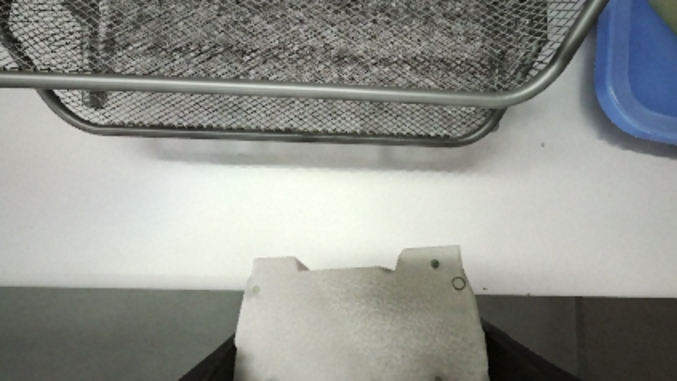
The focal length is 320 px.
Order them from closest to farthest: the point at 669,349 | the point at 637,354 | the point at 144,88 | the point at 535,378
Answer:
the point at 535,378
the point at 144,88
the point at 669,349
the point at 637,354

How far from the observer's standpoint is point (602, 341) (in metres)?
0.804

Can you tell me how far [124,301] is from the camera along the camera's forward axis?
3.121ft

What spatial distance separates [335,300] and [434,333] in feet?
0.104

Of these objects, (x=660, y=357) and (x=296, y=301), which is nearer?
(x=296, y=301)

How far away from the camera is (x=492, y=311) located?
36.43 inches

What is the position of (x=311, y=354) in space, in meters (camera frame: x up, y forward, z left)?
(-0.050, 0.097, 0.008)

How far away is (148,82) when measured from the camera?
0.127 meters

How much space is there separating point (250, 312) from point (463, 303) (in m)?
0.068

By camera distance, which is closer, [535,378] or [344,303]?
[535,378]

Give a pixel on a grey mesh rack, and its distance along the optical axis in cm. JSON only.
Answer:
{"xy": [82, 80], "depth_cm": 12.8}

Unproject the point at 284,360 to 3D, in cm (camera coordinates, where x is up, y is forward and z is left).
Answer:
(-5.2, 9.8, 1.6)

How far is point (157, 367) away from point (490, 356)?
3.574 ft

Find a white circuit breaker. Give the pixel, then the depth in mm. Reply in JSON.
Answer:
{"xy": [394, 375], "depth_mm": 90}

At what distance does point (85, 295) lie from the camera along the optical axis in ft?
3.136

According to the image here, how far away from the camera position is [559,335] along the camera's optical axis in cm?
91.2

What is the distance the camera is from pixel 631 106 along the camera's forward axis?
19.6cm

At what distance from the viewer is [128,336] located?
93.8 centimetres

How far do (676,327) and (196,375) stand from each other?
94.0cm
